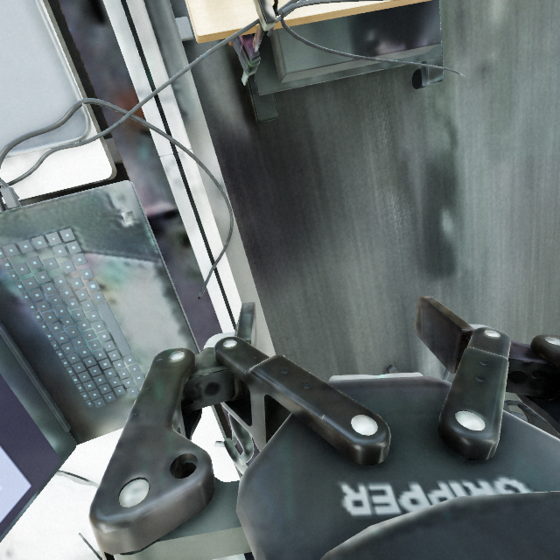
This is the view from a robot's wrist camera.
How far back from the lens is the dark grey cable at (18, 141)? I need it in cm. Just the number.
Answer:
39.3
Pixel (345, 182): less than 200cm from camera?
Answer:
yes
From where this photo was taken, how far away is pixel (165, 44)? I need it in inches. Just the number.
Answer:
22.3
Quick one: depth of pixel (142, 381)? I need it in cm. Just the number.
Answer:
52.2
